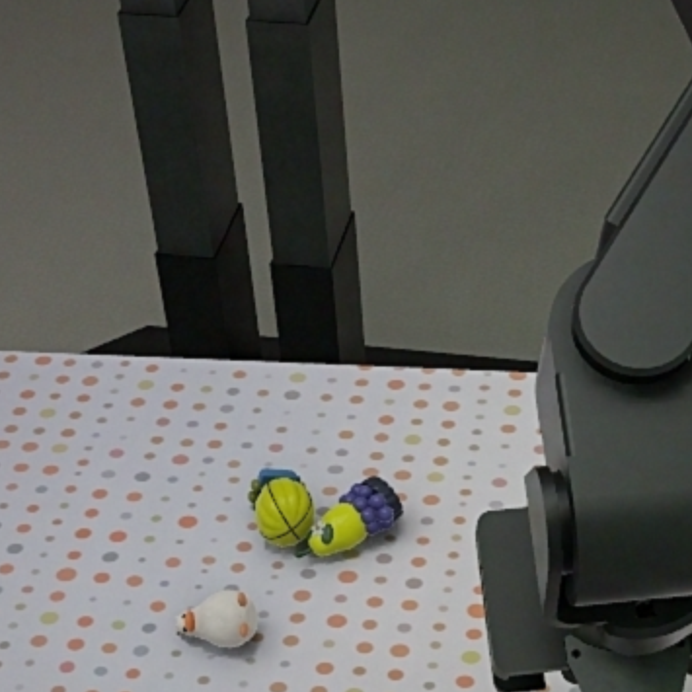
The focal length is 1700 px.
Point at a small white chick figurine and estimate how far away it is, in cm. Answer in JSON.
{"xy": [229, 609], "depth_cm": 81.7}
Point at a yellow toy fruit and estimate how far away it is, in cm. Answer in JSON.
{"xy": [273, 492], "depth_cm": 86.8}
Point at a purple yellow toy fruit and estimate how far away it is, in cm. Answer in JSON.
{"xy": [367, 509], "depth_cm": 86.8}
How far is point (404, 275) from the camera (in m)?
2.296
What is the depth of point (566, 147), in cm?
250.6
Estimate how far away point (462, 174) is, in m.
2.468
